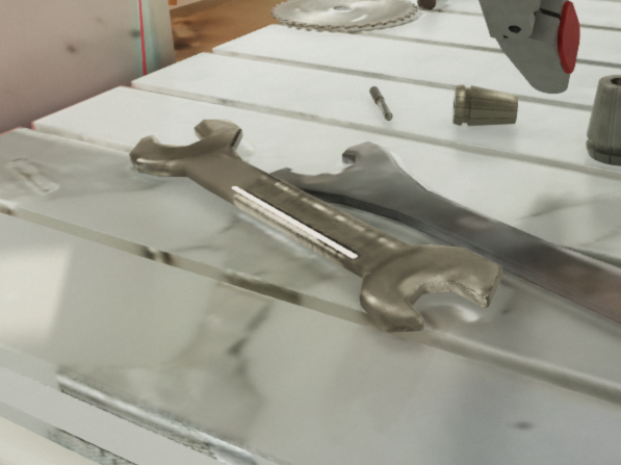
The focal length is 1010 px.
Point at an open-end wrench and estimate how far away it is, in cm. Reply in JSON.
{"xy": [367, 246], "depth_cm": 40.7}
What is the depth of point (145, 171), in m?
0.51
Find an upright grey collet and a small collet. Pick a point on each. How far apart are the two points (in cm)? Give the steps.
Upright grey collet: at (615, 101), depth ≈ 49.0 cm
Small collet: at (470, 99), depth ≈ 54.8 cm
Difference in the image plane ≈ 5.8 cm
Depth difference = 54.8 − 49.0 = 5.8 cm
Straight-line distance = √(difference in the image plane² + depth difference²) = √(5.8² + 5.8²) = 8.2 cm
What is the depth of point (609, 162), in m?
0.50
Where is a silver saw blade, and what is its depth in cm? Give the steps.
Position in the image: (361, 15)
Opposite edges: (270, 10), (416, 10)
Apparent span = 416 − 270 = 146 px
Actual span ≈ 11.7 cm
Distance = focal length × actual span ÷ apparent span = 1010 × 11.7 ÷ 146 = 80.9 cm
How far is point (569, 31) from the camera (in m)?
0.49
